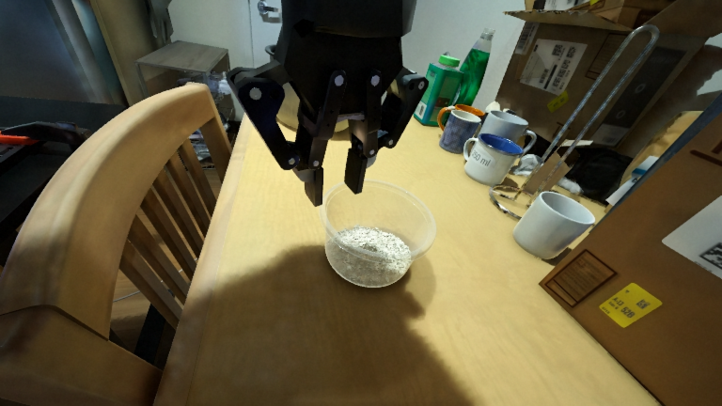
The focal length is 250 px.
Please determine whether the white mug seen at 491,155 is closer to the camera than the wooden chair seen at 45,345. (yes/no)

no

depth from camera for the clear bowl seen at 387,204
(Unit: metres) A rough figure will do.

0.36

What distance separates the green bottle seen at 468,87 from the camera, in metres? A rough figure will do.

0.73

From the camera, how far is point 283,67, in metres? A rough figure will do.

0.13

